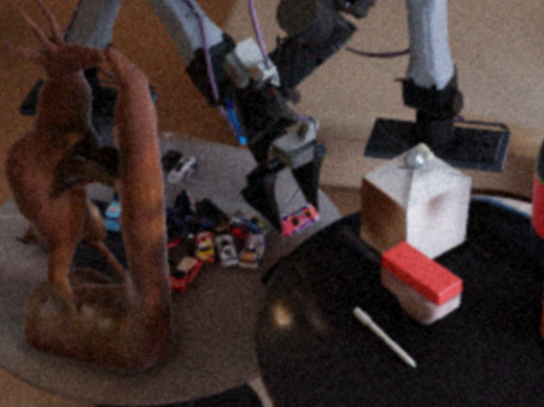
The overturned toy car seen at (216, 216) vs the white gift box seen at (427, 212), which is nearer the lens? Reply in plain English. Looking at the overturned toy car seen at (216, 216) and the white gift box seen at (427, 212), what sits nearer the lens is the white gift box.
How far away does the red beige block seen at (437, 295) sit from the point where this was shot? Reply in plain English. Measured from the camera, the red beige block seen at (437, 295) is 169 cm away.
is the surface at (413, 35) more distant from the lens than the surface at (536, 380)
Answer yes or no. yes
